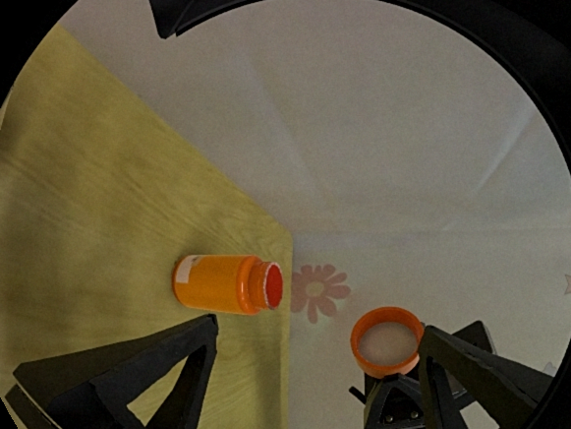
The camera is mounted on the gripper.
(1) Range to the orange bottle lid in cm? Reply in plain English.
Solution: I'd estimate 16.0 centimetres.
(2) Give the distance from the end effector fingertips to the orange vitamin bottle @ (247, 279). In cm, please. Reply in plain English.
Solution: Roughly 10.2 centimetres.
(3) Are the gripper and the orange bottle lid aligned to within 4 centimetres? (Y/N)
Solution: N
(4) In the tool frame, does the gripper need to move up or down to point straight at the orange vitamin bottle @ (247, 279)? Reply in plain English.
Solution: It's down in the gripper's frame.
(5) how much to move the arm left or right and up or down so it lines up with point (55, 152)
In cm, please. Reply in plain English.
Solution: It needs 16.6 centimetres left and 9.4 centimetres up.
